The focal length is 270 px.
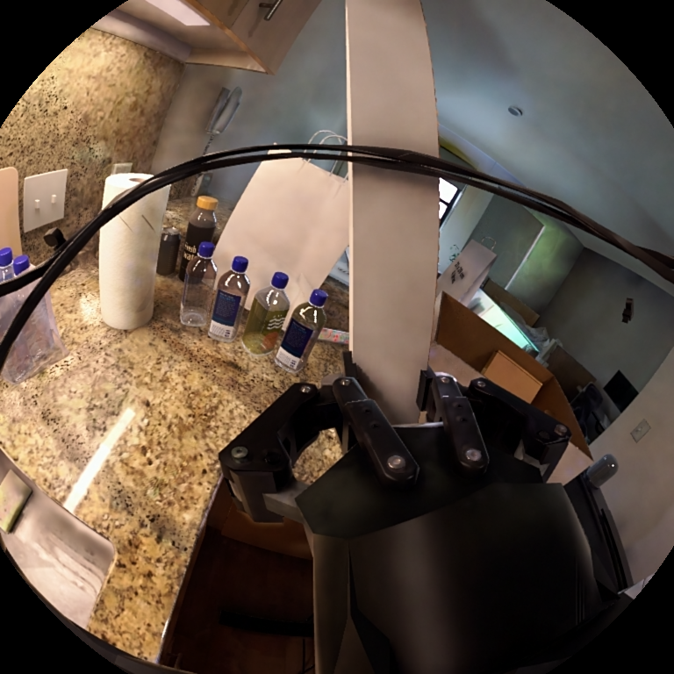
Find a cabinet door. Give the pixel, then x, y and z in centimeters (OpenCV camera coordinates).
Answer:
[265, 39], at (-14.6, -60.6, 30.3)

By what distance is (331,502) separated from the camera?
0.221ft

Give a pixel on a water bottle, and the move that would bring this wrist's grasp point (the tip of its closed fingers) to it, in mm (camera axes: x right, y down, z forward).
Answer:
[312, 319], offset (-71, -50, 321)

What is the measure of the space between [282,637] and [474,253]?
65.86 inches

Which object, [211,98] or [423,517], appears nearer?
[423,517]

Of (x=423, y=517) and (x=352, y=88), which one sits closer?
(x=423, y=517)

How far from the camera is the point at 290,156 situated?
0.103m

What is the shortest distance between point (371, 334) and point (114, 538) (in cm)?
37.1

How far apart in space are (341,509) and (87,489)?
0.377m

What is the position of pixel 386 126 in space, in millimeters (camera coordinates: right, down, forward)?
(23, -99, 101)

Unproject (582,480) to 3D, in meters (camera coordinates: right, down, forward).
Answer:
(1.183, 0.692, 0.805)

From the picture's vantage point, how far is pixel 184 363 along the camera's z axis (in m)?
0.449

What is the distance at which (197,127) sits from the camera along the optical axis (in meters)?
0.672

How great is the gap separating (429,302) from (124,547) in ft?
1.307

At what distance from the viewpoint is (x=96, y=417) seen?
0.924 ft

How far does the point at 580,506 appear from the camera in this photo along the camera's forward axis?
2.263ft

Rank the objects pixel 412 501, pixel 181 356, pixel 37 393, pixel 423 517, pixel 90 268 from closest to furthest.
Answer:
1. pixel 423 517
2. pixel 412 501
3. pixel 37 393
4. pixel 181 356
5. pixel 90 268

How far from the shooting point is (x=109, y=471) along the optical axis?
240mm

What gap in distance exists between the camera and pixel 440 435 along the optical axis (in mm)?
91
